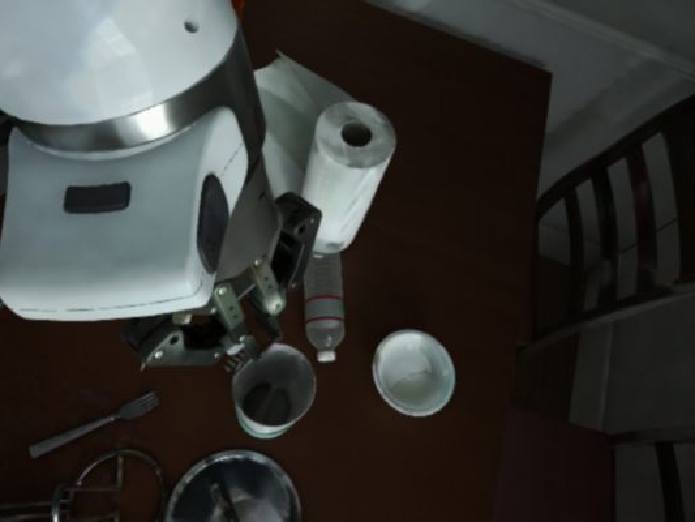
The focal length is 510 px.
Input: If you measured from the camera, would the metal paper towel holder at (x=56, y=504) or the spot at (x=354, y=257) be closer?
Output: the metal paper towel holder at (x=56, y=504)
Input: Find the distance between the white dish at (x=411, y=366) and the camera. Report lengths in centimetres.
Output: 84.9 centimetres
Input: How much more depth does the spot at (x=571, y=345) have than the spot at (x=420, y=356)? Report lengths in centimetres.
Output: 95.9 centimetres
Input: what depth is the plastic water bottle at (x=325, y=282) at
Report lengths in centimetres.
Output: 83.7 centimetres
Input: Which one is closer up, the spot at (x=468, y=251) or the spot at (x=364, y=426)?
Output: the spot at (x=364, y=426)
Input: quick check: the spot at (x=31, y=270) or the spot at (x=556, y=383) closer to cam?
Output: the spot at (x=31, y=270)
